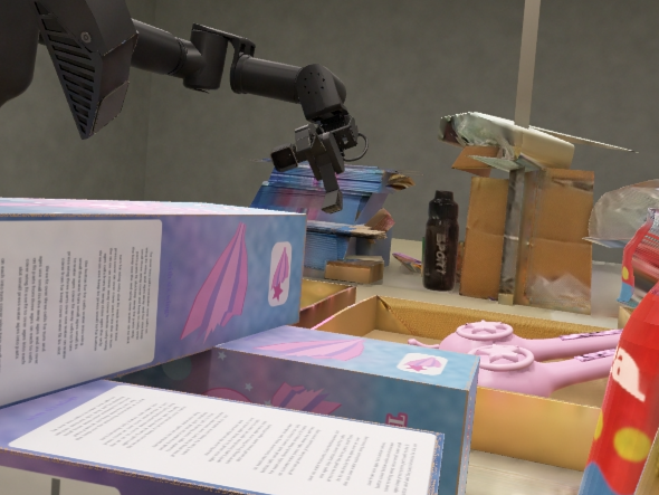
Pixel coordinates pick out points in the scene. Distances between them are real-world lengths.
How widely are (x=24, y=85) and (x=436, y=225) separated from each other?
80.6 cm

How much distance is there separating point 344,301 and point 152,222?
63.0 cm

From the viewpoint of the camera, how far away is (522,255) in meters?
1.26

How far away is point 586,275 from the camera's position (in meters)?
1.22

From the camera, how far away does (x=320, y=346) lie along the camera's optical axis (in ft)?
1.39

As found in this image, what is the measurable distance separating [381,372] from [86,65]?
227 mm

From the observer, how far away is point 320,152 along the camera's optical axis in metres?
1.19

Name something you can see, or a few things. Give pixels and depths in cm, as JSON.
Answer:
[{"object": "toy wand box", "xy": [169, 281], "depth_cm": 36.0}]

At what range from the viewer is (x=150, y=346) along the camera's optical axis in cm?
35.3

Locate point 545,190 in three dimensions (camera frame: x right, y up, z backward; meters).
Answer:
(0.431, 0.113, -1.241)

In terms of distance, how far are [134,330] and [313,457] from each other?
0.14 meters

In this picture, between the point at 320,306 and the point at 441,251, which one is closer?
the point at 320,306

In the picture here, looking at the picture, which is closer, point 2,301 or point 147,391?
point 2,301

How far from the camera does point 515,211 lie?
1.24 meters

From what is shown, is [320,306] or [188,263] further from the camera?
[320,306]

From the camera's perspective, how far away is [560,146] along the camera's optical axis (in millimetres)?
1213

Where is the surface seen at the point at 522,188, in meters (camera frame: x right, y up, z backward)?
(0.382, 0.117, -1.234)

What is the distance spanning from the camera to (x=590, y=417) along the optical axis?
488mm
